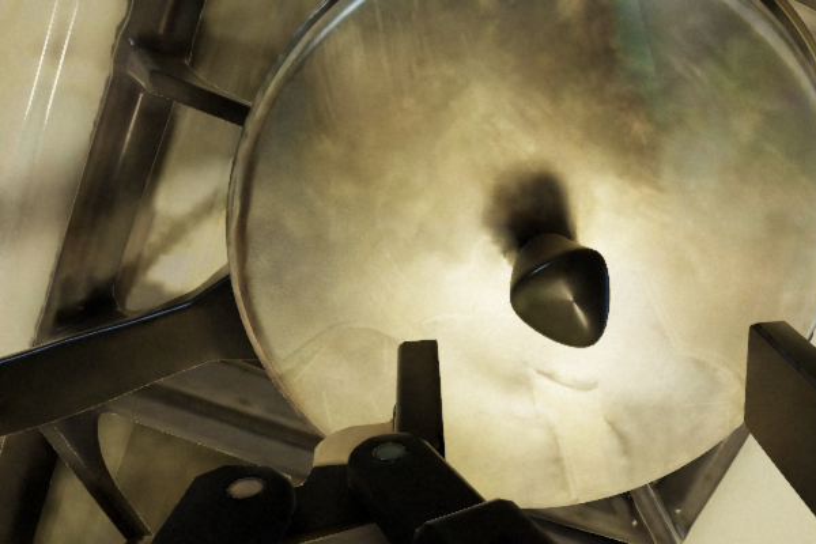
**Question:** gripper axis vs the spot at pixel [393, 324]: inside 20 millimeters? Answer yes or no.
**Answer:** no

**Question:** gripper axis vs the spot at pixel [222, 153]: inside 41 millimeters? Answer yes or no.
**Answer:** no

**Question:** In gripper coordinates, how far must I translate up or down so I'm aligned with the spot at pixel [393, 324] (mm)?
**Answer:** 12 down

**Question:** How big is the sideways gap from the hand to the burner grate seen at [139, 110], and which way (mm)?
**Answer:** 121 left

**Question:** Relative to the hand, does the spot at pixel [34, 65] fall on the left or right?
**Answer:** left

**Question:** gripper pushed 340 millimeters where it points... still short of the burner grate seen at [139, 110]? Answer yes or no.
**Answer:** no

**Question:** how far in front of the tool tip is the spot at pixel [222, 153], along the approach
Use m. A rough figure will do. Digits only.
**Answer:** 0.18

